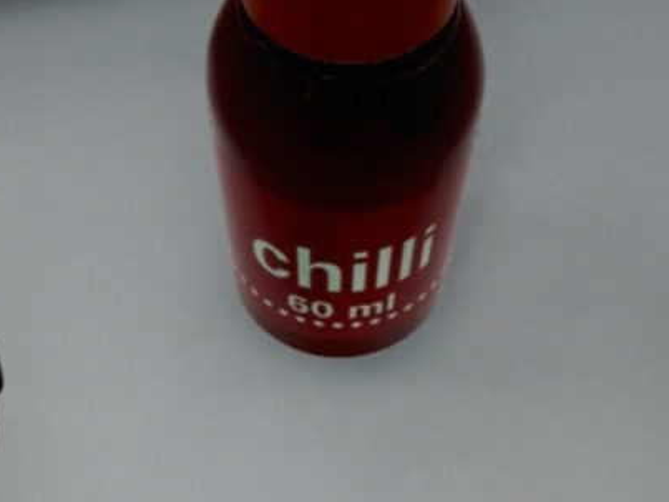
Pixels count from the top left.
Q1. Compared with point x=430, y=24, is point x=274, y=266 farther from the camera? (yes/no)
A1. yes

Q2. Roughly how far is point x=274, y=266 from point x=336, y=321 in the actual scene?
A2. Just about 0.7 inches.

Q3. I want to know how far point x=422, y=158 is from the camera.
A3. The depth is 5.5 inches.

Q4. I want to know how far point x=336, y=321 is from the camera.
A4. Roughly 7.0 inches from the viewpoint.

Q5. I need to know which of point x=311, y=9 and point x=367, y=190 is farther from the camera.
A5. Point x=367, y=190.

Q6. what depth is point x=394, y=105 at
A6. The camera is 5.2 inches from point x=394, y=105.

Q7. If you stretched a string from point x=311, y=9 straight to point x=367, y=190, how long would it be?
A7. My estimate is 1.2 inches.

